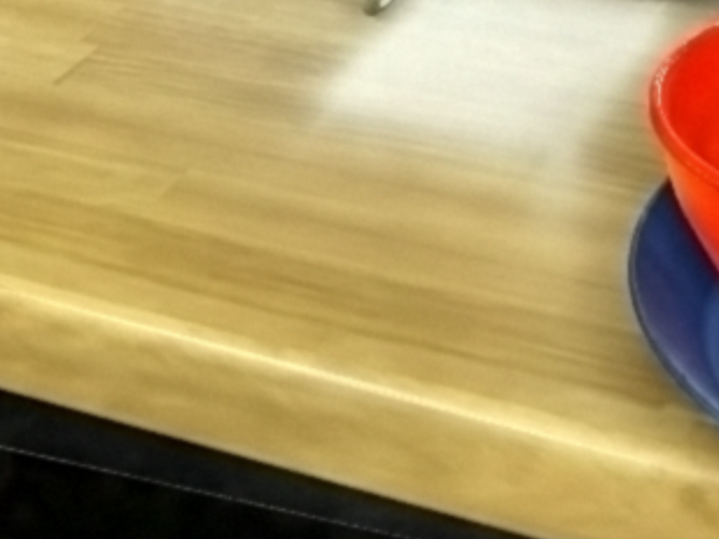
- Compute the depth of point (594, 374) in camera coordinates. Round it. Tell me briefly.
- The distance between the lens and point (594, 374) is 0.49 m.
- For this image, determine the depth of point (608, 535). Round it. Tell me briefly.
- The camera sees point (608, 535) at a depth of 0.49 m.
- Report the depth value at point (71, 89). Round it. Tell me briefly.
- From the lens, point (71, 89) is about 0.62 m away.
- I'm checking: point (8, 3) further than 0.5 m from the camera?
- Yes.
